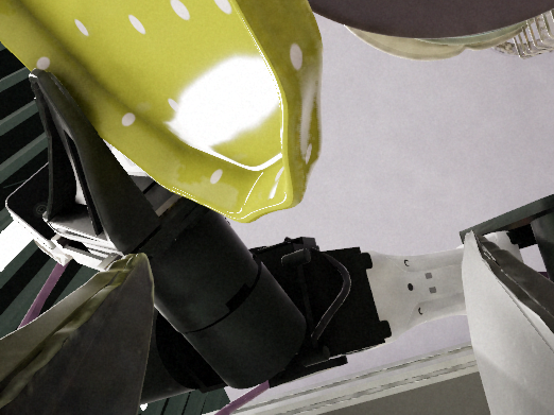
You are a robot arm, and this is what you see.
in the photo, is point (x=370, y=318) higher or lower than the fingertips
lower
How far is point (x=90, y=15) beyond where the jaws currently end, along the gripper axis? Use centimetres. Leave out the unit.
12.7
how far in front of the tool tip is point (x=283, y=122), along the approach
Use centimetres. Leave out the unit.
3.7
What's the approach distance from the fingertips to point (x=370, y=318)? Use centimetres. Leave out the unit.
12.7
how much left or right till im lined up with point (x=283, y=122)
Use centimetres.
left 0.5
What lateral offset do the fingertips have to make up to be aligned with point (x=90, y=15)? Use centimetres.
left 7.6
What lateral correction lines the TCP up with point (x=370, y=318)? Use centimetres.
right 3.4
